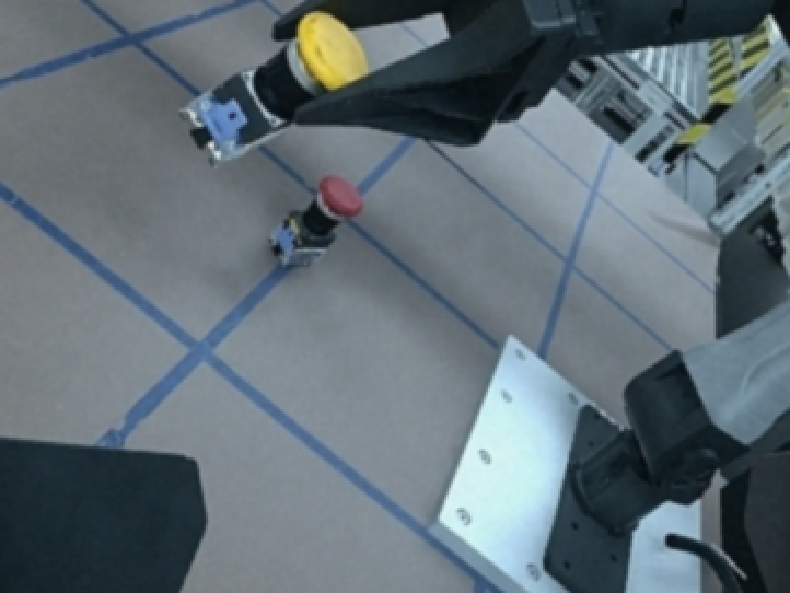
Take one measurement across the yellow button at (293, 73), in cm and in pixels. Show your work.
Actual size ≈ 8.5 cm
Endpoints: (194, 140), (352, 34)
Size in pixels = √((352 − 194)² + (140 − 34)²) = 190 px
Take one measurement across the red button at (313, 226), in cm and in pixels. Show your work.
Actual size ≈ 8.5 cm
Endpoints: (280, 260), (354, 186)
Size in pixels = √((354 − 280)² + (260 − 186)²) = 105 px
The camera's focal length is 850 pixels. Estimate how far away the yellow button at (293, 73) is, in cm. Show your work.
Distance = focal length × actual size / size in pixels = 850 × 8.5 / 190 = 38.0 cm
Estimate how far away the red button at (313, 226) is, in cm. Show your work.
Distance = focal length × actual size / size in pixels = 850 × 8.5 / 105 = 68.8 cm
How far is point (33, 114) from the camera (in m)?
0.620
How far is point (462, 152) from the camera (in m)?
1.042
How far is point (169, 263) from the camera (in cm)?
60.5
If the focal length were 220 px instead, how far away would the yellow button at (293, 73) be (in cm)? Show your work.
Distance = focal length × actual size / size in pixels = 220 × 8.5 / 190 = 9.8 cm
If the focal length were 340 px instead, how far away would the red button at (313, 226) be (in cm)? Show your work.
Distance = focal length × actual size / size in pixels = 340 × 8.5 / 105 = 27.5 cm
